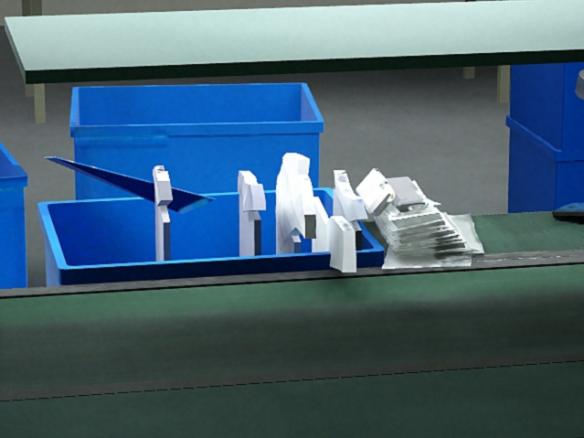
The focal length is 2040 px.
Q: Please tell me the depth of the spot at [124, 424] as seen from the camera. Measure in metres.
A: 2.89 meters, roughly.
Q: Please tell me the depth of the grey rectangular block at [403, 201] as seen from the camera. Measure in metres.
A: 3.63 meters, roughly.
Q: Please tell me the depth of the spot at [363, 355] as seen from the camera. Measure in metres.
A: 3.19 meters, roughly.
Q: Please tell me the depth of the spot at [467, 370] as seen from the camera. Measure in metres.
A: 3.11 meters, roughly.
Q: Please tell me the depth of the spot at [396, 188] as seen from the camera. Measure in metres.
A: 3.76 meters, roughly.
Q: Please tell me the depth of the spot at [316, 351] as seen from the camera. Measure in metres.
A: 3.20 meters, roughly.
